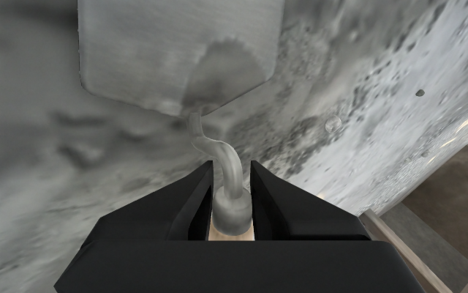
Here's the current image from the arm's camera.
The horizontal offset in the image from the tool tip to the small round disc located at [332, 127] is 11.9 centimetres right.
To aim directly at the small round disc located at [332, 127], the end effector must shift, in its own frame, down.
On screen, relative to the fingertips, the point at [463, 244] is lower.
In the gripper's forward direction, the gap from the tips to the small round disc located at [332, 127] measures 14.9 centimetres.
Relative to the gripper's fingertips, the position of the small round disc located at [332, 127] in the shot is higher.
